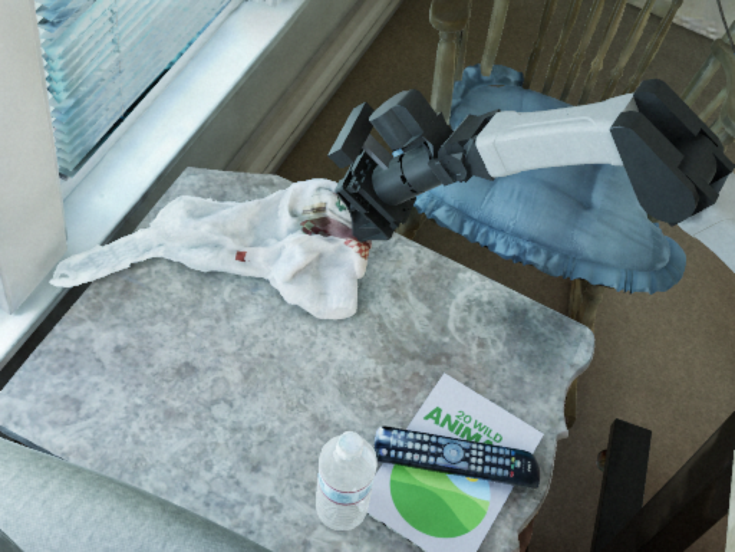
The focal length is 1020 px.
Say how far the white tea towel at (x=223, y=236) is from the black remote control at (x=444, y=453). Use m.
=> As the crow flies, the white tea towel at (x=223, y=236) to the black remote control at (x=444, y=453) is 0.42 m.
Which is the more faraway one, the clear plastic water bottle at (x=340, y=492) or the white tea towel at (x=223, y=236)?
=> Checking the clear plastic water bottle at (x=340, y=492) against the white tea towel at (x=223, y=236), the farther from the camera turns out to be the white tea towel.
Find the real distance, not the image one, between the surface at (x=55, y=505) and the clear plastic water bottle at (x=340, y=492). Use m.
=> In the real scene, the surface at (x=55, y=505) and the clear plastic water bottle at (x=340, y=492) are separated by 0.30 m, point to point.
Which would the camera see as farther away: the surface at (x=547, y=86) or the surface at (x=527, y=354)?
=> Comparing the surface at (x=547, y=86) with the surface at (x=527, y=354), the object at greater depth is the surface at (x=547, y=86).
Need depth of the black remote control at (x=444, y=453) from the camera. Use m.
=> The camera is separated from the black remote control at (x=444, y=453) by 1.27 m.
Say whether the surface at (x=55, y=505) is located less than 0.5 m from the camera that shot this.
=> no
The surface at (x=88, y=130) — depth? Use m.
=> As far as I can tell, the surface at (x=88, y=130) is 1.34 m from the camera.
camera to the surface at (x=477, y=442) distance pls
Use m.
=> The distance from the camera to the surface at (x=477, y=442) is 1.29 m.
